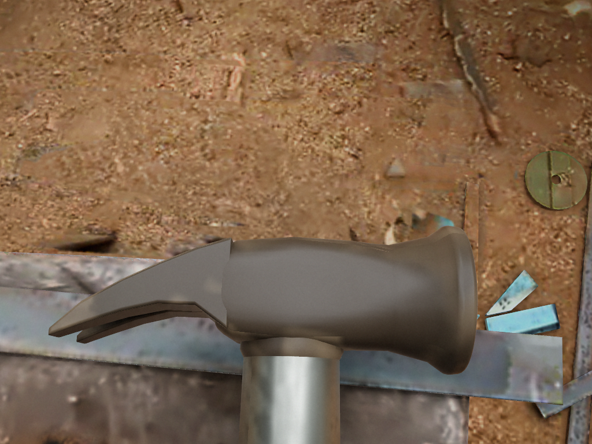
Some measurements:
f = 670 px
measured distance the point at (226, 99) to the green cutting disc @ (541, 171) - 33 cm
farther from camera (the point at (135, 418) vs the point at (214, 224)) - the point at (214, 224)
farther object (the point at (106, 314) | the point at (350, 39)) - the point at (350, 39)
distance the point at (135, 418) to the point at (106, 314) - 7 cm
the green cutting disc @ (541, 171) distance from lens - 69 cm
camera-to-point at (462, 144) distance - 70 cm
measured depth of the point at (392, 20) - 74 cm
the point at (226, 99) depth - 70 cm
